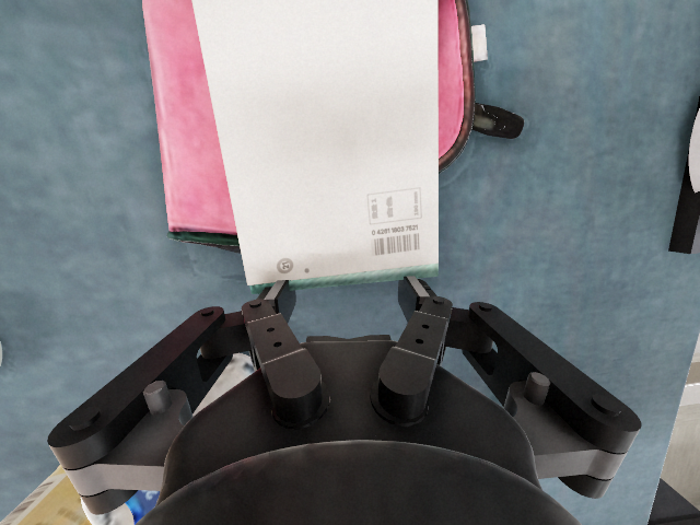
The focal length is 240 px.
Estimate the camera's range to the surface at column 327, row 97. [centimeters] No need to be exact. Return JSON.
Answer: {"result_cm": 12}
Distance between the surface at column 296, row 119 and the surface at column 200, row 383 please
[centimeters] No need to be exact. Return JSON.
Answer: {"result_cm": 12}
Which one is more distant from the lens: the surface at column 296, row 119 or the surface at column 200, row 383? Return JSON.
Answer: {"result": "surface at column 296, row 119"}
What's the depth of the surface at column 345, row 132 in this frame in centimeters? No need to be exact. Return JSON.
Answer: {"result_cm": 12}
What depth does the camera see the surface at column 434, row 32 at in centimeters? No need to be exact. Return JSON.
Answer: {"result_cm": 11}
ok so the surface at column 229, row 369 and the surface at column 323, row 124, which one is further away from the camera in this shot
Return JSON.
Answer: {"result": "surface at column 229, row 369"}
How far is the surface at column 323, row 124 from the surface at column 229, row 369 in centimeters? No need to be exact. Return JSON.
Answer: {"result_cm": 17}
